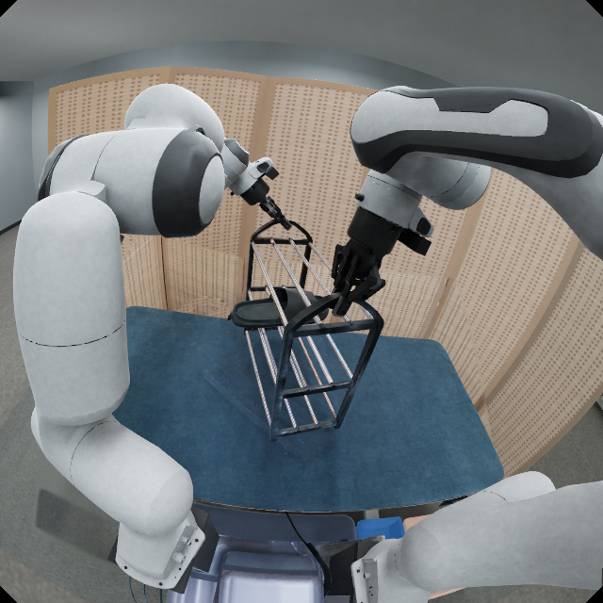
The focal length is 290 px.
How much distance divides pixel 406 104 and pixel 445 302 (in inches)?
53.57

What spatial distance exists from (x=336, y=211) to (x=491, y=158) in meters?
1.164

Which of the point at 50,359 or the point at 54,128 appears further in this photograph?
the point at 54,128

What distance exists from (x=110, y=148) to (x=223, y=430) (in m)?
0.698

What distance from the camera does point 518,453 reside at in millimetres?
988

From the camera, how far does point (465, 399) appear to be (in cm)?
88.2

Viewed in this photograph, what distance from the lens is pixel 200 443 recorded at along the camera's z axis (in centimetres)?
64.5

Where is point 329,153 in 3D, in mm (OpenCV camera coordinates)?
(122, -650, 1133)

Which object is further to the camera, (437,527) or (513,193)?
(513,193)

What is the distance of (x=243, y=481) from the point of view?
0.577m

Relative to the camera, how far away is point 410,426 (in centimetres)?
77.5

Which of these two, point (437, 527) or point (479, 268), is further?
point (479, 268)

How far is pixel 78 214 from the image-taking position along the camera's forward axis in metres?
0.152

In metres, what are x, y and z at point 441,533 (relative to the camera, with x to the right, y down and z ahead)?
(0.145, 0.241, 0.202)

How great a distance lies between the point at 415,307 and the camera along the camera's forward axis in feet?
4.721

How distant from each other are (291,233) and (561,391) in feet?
4.822

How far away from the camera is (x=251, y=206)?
1305mm
